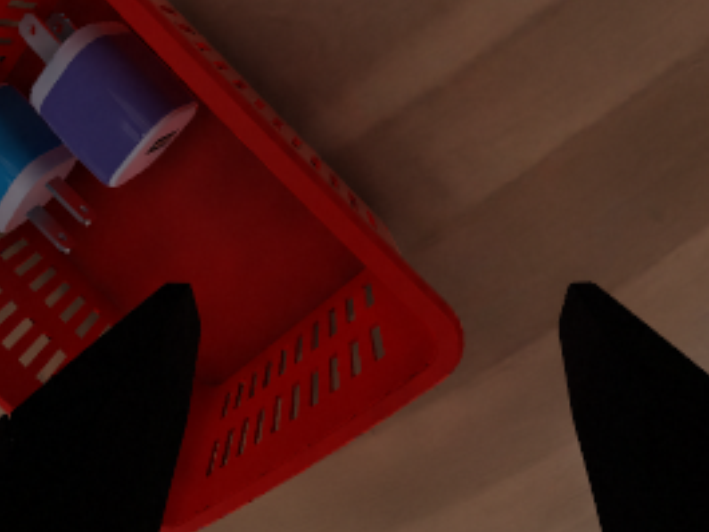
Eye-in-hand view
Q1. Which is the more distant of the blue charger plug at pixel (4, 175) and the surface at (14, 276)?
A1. surface at (14, 276)

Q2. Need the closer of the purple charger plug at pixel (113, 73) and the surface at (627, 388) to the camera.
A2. surface at (627, 388)

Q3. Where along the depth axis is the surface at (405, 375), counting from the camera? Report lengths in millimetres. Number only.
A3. 115

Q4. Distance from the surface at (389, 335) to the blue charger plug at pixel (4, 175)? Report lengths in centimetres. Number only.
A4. 10.6

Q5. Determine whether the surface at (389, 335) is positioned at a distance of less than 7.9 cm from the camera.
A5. no

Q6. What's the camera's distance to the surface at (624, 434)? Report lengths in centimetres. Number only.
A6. 6.3

